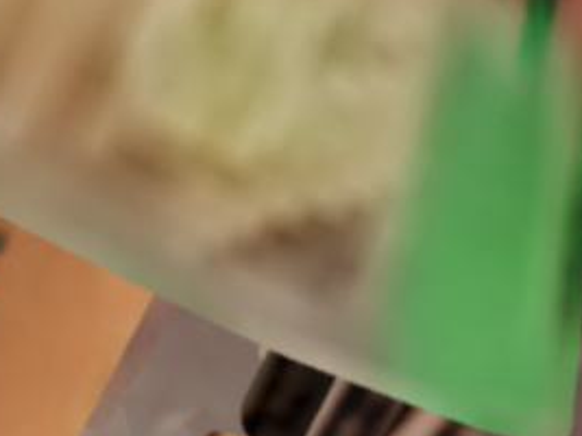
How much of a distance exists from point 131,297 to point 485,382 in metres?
0.214

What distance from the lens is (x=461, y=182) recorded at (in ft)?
1.091

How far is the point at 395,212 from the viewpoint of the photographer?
1.080 feet

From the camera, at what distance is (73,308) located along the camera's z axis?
542mm

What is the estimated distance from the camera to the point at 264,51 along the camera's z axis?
0.319 metres

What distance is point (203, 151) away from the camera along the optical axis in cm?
31.9

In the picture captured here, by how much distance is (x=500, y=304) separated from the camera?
335 mm

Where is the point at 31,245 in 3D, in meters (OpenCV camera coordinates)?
(-0.048, 0.005, 0.535)

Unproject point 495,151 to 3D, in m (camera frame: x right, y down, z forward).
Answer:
(0.024, -0.008, 0.336)

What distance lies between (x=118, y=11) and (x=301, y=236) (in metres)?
0.035

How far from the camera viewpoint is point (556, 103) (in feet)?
1.142

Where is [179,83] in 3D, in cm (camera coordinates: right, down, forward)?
(-1.2, -1.5, 31.7)

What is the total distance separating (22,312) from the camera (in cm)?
54.2

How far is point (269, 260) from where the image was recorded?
1.070 ft
